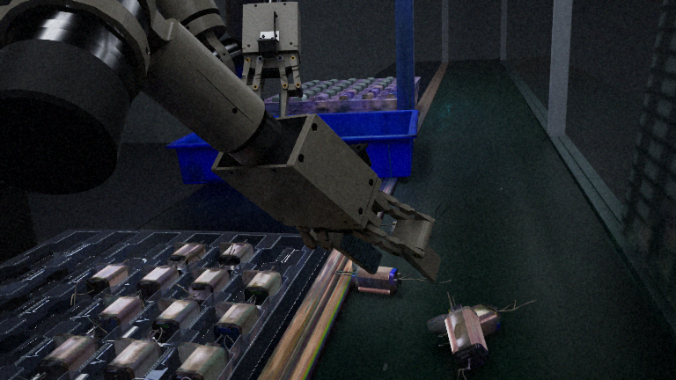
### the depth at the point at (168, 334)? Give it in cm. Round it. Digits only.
51

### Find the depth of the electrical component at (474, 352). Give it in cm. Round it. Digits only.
45

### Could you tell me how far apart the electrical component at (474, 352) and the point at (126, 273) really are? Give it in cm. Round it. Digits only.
38

